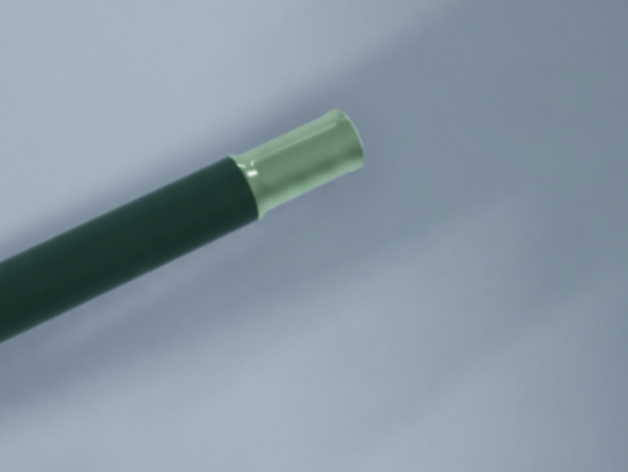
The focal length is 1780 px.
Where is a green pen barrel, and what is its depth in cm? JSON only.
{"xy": [218, 210], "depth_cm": 26.5}
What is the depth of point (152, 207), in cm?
26.4
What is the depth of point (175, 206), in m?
0.264
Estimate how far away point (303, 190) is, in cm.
27.1
